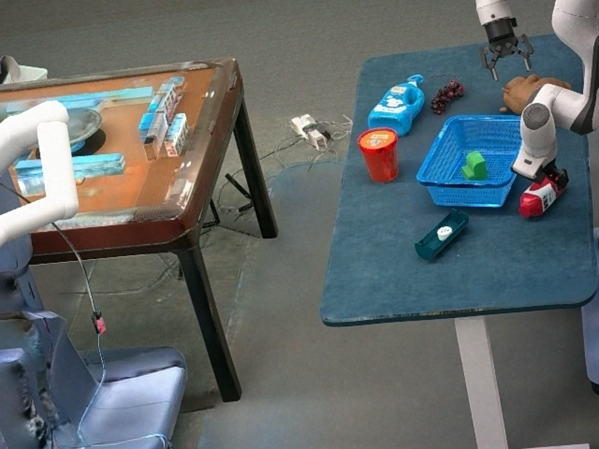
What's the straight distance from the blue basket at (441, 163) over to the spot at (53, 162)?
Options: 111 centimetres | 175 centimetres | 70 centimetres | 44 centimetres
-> 111 centimetres
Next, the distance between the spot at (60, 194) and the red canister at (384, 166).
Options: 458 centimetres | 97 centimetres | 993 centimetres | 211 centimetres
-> 97 centimetres
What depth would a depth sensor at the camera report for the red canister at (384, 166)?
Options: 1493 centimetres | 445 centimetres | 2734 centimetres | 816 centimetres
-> 445 centimetres
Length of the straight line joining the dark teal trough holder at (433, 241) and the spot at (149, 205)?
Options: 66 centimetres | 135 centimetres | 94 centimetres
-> 94 centimetres
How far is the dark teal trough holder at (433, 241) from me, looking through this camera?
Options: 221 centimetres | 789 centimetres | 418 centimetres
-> 418 centimetres
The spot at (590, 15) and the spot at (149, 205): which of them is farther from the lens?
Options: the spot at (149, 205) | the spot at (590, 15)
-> the spot at (149, 205)
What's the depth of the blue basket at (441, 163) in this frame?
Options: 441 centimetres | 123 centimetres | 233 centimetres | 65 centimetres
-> 441 centimetres
